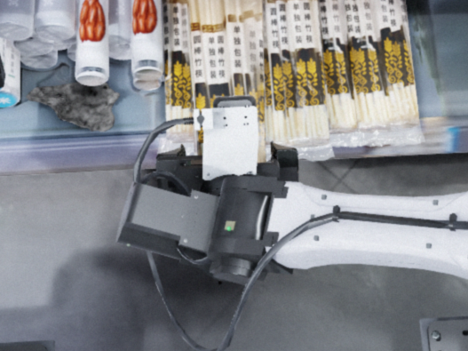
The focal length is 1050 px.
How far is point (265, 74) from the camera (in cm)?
117.5
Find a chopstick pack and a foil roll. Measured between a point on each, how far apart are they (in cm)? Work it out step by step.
Chopstick pack: pixel (397, 114), depth ≈ 118.4 cm
Foil roll: pixel (149, 62), depth ≈ 116.6 cm
Difference across the image ≈ 28.4 cm
Depth difference = 118.4 - 116.6 = 1.8 cm
Distance = √(difference across the image² + depth difference²) = √(28.4² + 1.8²) = 28.5 cm
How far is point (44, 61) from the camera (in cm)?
125.0
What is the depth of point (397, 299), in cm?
135.3
